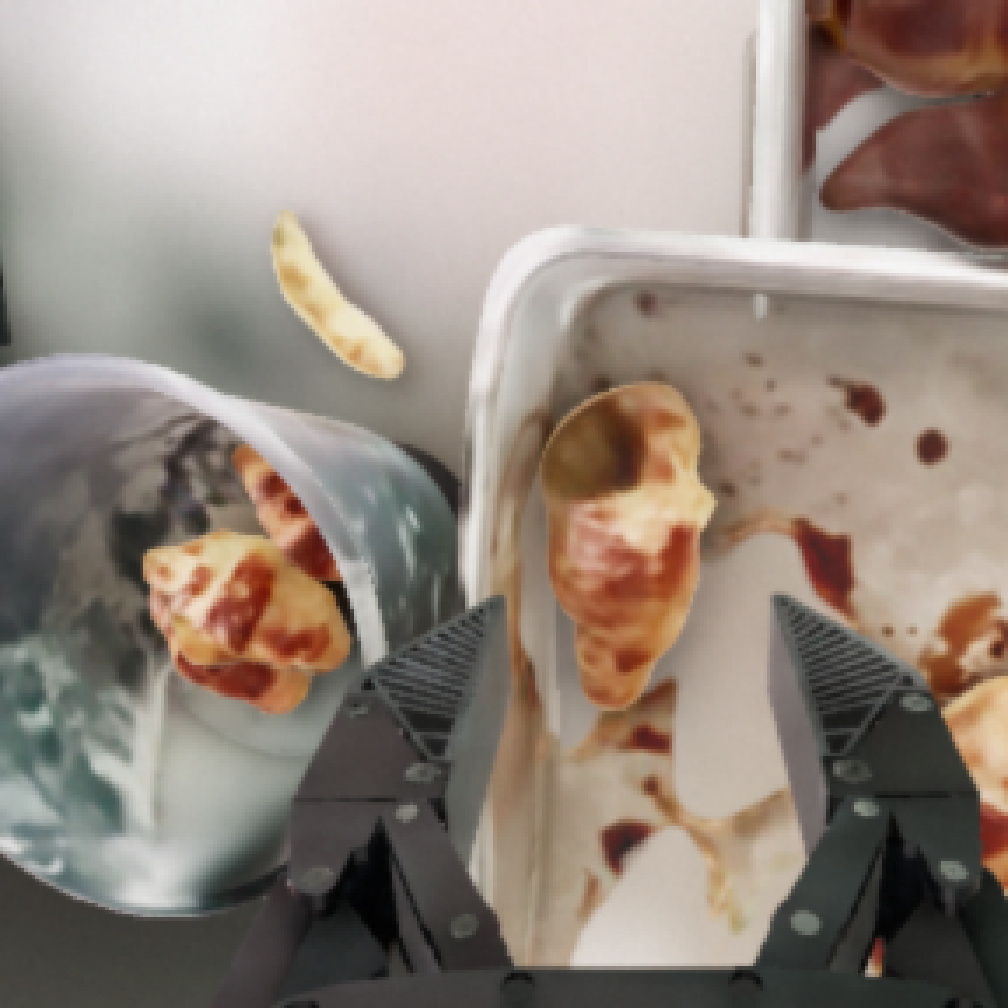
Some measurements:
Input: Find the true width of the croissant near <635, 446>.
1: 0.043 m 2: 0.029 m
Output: 1: 0.043 m
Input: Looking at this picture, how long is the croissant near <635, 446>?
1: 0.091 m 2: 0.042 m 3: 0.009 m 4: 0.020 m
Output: 1: 0.091 m
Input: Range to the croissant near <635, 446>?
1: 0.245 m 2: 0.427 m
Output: 1: 0.245 m
